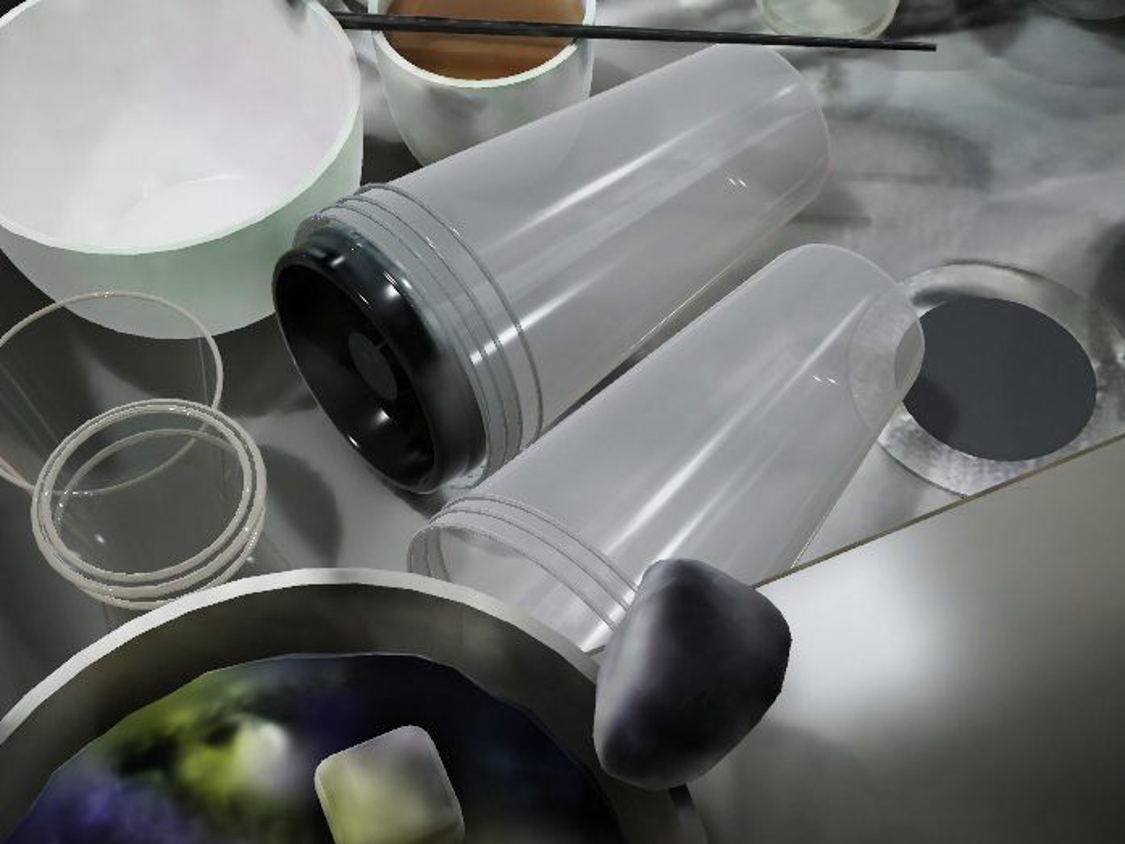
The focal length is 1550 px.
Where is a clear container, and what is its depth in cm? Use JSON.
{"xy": [538, 271], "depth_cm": 49.6}
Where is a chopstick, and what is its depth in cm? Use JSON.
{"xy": [436, 25], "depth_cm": 58.0}
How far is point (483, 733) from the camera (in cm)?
26.0
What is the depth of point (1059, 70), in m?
0.673
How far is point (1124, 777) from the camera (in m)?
0.300
